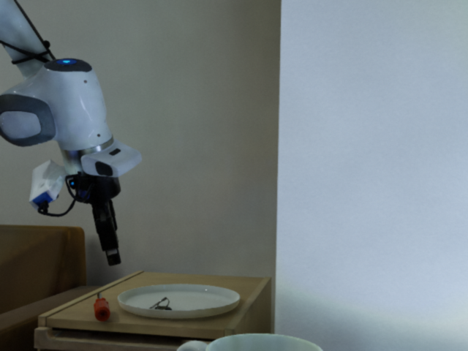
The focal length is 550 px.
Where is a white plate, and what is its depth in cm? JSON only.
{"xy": [188, 303], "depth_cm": 118.3}
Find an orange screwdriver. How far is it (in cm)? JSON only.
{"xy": [101, 313], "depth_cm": 105.4}
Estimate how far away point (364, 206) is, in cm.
74.7
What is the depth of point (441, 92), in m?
0.730
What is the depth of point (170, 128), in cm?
180.0
